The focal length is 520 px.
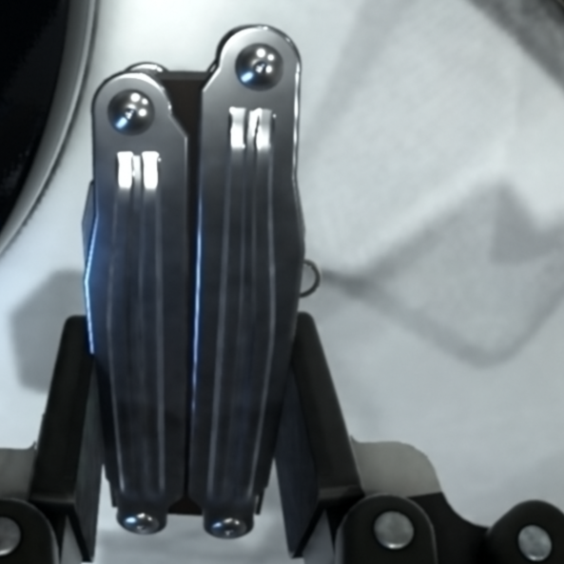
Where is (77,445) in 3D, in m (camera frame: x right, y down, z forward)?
(-0.026, 0.022, 0.062)

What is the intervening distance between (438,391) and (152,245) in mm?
129

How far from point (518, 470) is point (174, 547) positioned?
0.147 m

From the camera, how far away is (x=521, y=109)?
12.6 centimetres

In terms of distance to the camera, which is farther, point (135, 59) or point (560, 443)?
point (560, 443)

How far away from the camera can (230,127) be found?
62 millimetres

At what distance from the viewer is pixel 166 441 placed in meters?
0.086

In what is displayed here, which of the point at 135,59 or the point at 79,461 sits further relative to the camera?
the point at 135,59

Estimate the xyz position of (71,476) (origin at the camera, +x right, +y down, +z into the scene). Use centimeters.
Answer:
(-2.5, 2.5, 5.8)

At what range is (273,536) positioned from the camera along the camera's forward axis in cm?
19.6

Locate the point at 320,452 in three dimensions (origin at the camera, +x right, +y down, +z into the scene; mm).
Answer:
(6, 22, 67)

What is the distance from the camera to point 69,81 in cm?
9.6

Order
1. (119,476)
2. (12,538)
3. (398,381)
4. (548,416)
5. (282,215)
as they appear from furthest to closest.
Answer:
(548,416) > (398,381) > (119,476) > (282,215) > (12,538)

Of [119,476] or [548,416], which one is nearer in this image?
[119,476]

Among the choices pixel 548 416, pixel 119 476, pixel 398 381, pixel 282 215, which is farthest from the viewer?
pixel 548 416

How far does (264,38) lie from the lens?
0.058 m

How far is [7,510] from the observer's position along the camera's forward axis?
0.050m

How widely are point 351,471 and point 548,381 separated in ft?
0.467

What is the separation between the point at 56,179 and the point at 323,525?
0.326 ft

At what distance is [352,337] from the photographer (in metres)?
0.152

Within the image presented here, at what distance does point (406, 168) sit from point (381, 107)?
0.056 ft

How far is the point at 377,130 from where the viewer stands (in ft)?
0.406
